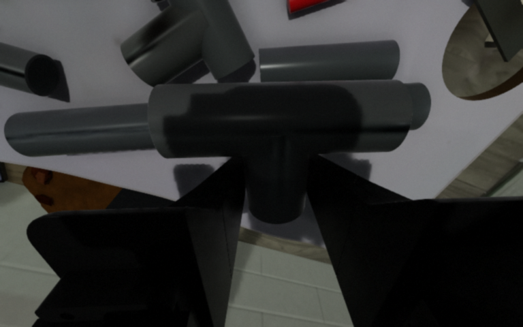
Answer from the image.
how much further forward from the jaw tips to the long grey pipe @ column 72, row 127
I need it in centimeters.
about 5.1 cm
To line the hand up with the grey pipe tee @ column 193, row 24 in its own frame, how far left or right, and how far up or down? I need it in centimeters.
left by 4.1 cm; up by 6.2 cm
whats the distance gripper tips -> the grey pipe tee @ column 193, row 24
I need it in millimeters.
about 89 mm
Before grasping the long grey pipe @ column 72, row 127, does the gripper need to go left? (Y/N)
Y
